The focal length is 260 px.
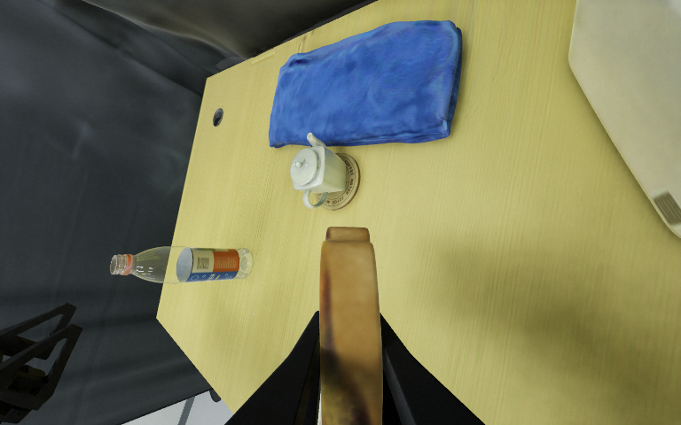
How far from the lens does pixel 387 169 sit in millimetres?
367

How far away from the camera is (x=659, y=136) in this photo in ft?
0.514

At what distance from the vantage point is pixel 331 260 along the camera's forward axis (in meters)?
0.094

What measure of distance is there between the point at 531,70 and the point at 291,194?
0.386 m

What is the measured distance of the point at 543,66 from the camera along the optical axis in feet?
0.881

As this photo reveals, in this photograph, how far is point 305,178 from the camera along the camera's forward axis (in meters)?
0.354

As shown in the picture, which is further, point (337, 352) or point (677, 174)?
point (677, 174)

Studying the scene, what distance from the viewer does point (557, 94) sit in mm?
258

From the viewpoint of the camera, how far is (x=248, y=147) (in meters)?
0.612

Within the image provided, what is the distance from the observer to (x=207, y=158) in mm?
747

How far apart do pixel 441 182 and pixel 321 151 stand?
0.533ft

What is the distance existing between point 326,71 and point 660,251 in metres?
0.445

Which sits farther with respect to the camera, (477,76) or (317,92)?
(317,92)

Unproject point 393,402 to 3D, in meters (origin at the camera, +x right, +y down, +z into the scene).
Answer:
(0.019, 0.068, 0.091)

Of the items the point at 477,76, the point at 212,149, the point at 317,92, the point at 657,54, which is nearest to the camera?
the point at 657,54

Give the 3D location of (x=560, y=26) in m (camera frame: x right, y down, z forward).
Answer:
(0.227, -0.192, 0.264)

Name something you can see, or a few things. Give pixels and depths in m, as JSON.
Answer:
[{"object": "blue towel", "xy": [328, 90], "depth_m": 0.416}, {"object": "teapot lid", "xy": [300, 169], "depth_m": 0.362}, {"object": "bread slice", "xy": [363, 362], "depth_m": 0.082}, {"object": "clear water bottle", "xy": [206, 265], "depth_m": 0.450}]

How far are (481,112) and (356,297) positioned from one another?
11.95 inches
